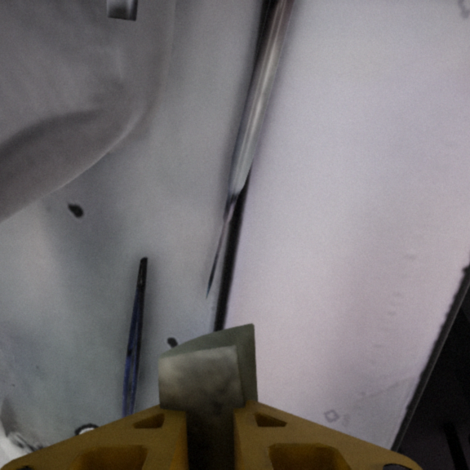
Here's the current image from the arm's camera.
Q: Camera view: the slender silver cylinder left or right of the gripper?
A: right
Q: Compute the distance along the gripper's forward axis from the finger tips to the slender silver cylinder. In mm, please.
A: 112 mm
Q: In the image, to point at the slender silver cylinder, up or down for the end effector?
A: up
